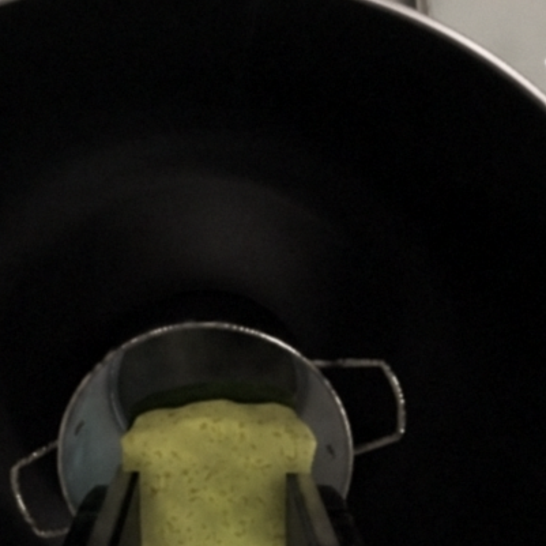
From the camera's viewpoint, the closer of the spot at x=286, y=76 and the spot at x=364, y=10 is the spot at x=364, y=10.
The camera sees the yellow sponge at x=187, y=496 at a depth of 119 mm.
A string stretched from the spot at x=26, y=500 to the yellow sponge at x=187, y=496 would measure 135 mm.
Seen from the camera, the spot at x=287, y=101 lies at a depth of 175 mm.
